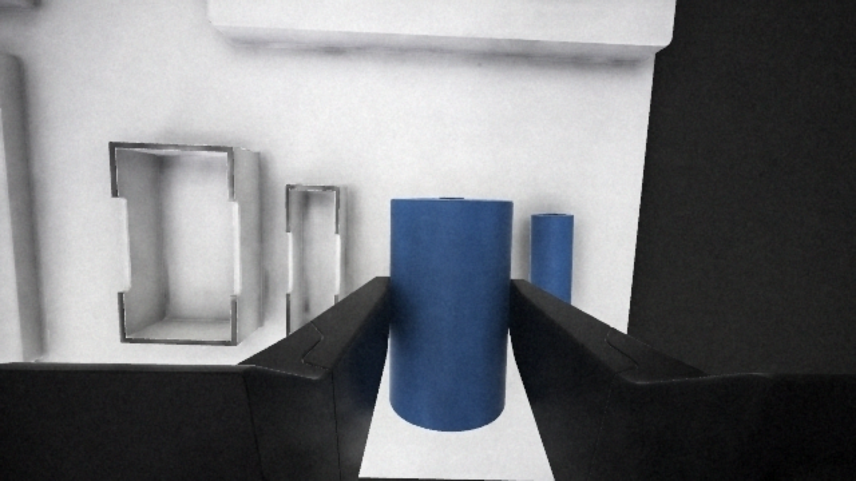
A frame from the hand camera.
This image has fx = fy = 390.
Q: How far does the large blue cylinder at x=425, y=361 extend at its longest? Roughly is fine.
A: 0.06 m
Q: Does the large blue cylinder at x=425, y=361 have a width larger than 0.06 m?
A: no
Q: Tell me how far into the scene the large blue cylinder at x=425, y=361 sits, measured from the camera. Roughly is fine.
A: 0.10 m
